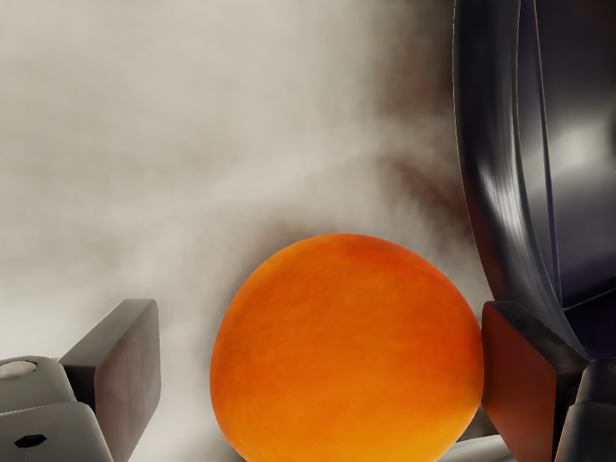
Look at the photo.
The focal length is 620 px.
Q1. nearer the camera? pixel (524, 205) or the orange fruit at (346, 334)
A1. The orange fruit at (346, 334)

Q2. Please tell me the depth of pixel (535, 224) as seen from the camera. In centimeters, please.
A2. 14.1 cm

Q3. How far off is pixel (304, 326) from the orange fruit at (346, 334)? In centimeters, please.
A3. 0.8 cm

